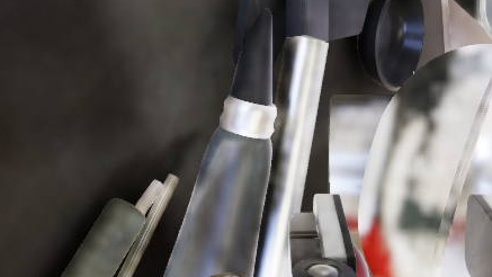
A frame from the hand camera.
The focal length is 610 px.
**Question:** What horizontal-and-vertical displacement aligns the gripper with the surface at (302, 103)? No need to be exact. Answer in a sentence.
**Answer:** Before approaching the surface at (302, 103), the arm must first move 0.03 m to the left and 0.03 m up.

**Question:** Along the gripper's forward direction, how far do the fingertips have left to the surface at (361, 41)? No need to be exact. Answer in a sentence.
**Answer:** Ignoring sideways offset, the surface at (361, 41) is ahead of the fingertips along the gripper's pointing direction by 0.08 m.

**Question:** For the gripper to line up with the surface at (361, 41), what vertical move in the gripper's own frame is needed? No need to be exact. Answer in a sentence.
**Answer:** Measured in the wrist cam image, the surface at (361, 41)'s vertical distance from the end effector's aim line is 0.04 m up.

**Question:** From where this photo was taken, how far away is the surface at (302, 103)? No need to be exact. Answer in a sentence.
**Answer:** The estimated depth of the surface at (302, 103) from the camera is 0.16 m.

